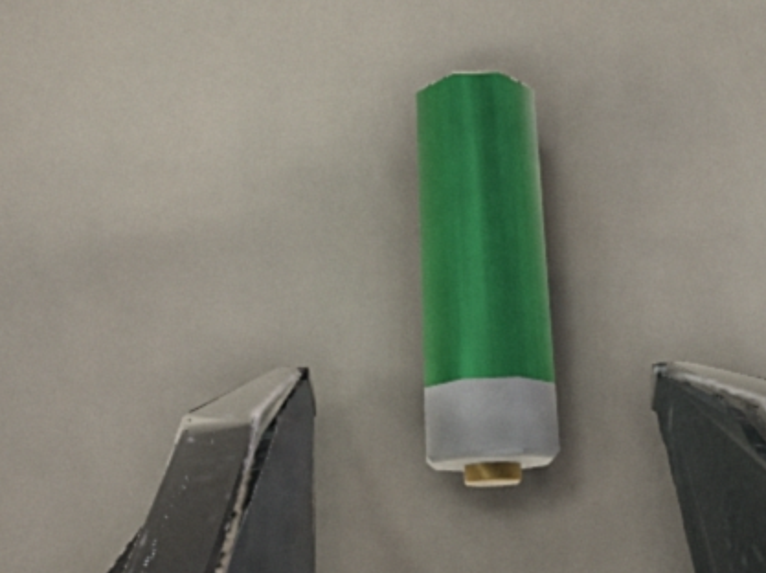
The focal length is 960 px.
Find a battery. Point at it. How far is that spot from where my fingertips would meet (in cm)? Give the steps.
Where the fingertips would meet: pixel (483, 389), depth ≈ 10.7 cm
Battery: pixel (507, 360), depth ≈ 9.9 cm
Forward = object depth − fingertip depth = 9.9 − 10.7 = -0.8 cm
Right of the fingertips ≈ 0.2 cm
Down from the fingertips ≈ -0.4 cm
Straight-line distance = √(forward² + right² + down²) = √((-0.8)² + 0.2² + (-0.4)²) = 0.9 cm
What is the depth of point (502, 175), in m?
0.105
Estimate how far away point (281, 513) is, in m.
0.081
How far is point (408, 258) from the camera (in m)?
0.118
